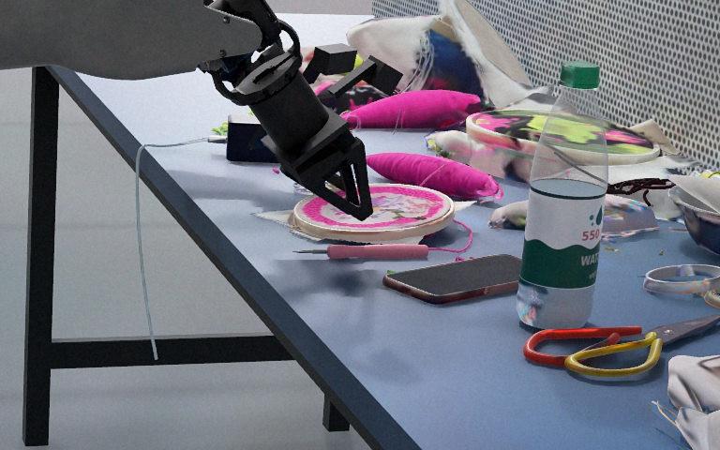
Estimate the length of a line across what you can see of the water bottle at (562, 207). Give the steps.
Actual size ≈ 6.4 cm
Edge pixels: (527, 203), (603, 212)
Size in pixels = √((603 − 527)² + (212 − 203)²) = 77 px
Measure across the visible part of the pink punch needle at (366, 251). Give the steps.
Actual size ≈ 13.4 cm
Edge pixels: (292, 251), (428, 251)
Size in pixels = 428 − 292 = 136 px
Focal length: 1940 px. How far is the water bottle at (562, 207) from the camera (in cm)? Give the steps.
Distance = focal length × actual size / size in pixels = 1940 × 6.4 / 77 = 161.2 cm
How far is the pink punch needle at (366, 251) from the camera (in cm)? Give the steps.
Distance = focal length × actual size / size in pixels = 1940 × 13.4 / 136 = 191.1 cm
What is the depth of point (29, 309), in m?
3.288
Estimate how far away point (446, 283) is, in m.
1.758
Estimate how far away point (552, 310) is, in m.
1.653
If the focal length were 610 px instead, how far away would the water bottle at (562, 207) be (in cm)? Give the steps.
Distance = focal length × actual size / size in pixels = 610 × 6.4 / 77 = 50.7 cm
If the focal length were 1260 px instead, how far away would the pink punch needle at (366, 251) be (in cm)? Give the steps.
Distance = focal length × actual size / size in pixels = 1260 × 13.4 / 136 = 124.1 cm
